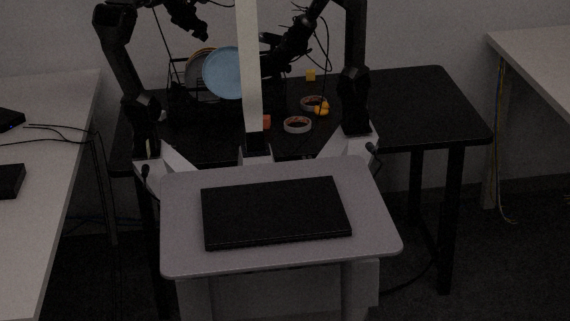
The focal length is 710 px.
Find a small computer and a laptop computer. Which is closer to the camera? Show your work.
Small computer: at (8, 121), depth ≈ 227.7 cm
Laptop computer: at (258, 217), depth ≈ 159.2 cm
Depths: 159.2 < 227.7
Answer: laptop computer
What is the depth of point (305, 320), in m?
1.78
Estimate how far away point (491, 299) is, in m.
2.55
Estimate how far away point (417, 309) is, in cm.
253.5
